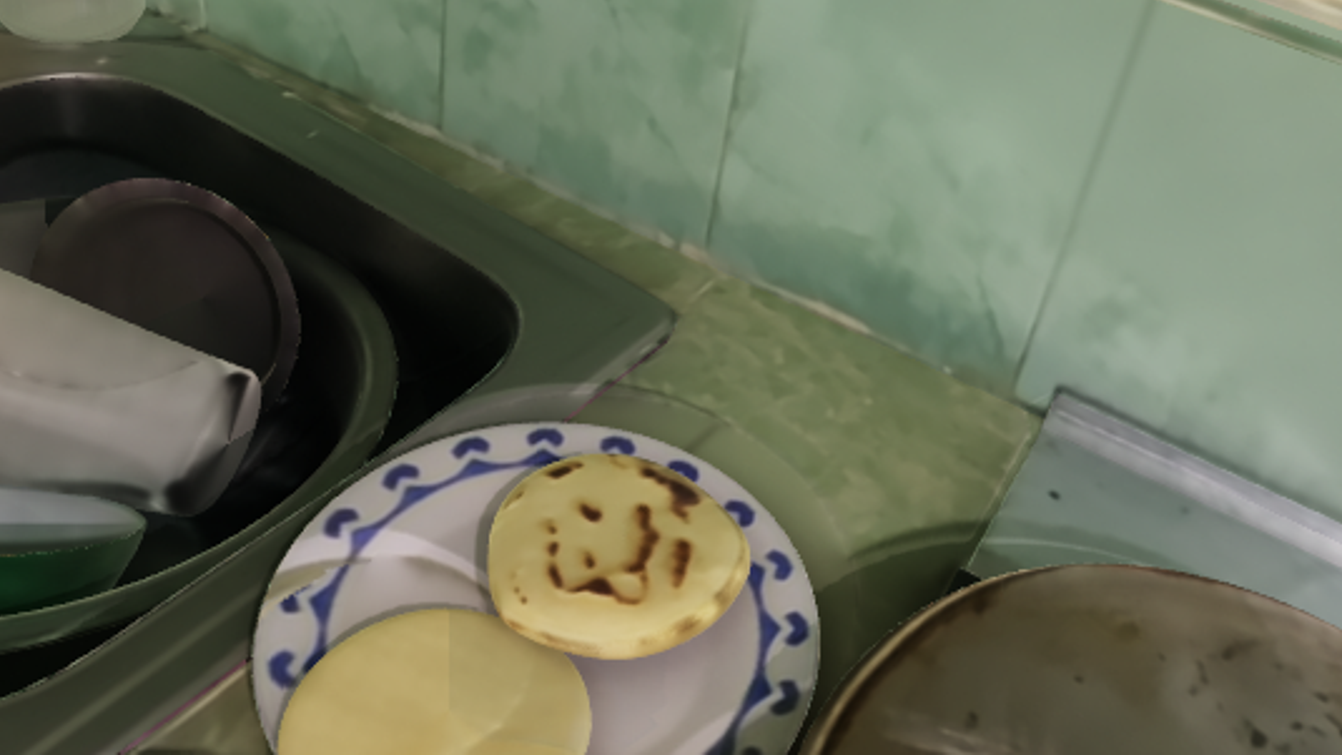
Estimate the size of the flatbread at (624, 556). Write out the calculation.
Actual size ≈ 10.7 cm
Opposite edges: (489, 556), (750, 556)
Size in pixels = 750 - 489 = 261 px
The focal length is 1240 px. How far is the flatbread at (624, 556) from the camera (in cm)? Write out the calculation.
Depth = focal length × actual size / size in pixels = 1240 × 10.7 / 261 = 50.8 cm
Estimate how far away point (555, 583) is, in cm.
49.2
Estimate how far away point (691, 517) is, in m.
0.536
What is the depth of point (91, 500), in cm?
64.9
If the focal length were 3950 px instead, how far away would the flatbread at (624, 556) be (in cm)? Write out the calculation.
Depth = focal length × actual size / size in pixels = 3950 × 10.7 / 261 = 161.9 cm
